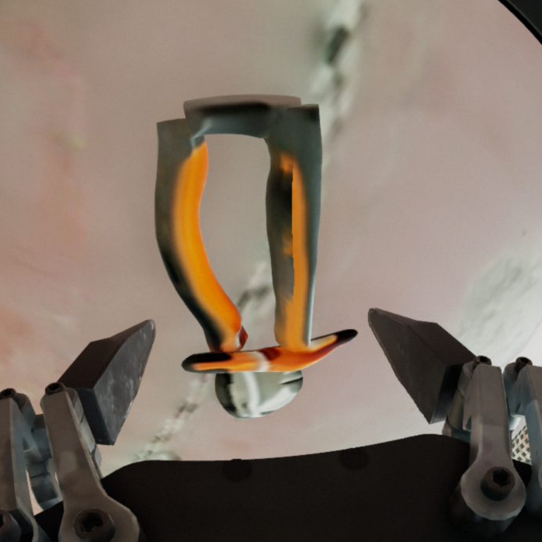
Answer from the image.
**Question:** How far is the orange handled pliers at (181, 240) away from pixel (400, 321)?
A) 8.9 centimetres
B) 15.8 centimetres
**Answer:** A)

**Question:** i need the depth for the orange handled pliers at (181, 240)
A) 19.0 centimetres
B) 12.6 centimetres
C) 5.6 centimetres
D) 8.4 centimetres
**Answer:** B)

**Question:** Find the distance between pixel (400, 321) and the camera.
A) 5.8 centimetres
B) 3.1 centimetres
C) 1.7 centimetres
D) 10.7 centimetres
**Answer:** D)

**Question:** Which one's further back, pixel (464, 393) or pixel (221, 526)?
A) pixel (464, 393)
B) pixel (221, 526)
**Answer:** A)

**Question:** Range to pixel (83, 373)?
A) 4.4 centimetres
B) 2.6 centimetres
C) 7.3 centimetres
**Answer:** C)

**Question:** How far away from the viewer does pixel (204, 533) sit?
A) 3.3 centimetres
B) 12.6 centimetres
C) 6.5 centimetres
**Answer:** A)

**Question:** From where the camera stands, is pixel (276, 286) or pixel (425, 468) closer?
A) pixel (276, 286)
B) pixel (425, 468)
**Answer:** B)

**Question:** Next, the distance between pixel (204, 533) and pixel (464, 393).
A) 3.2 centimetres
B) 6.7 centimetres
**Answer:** B)

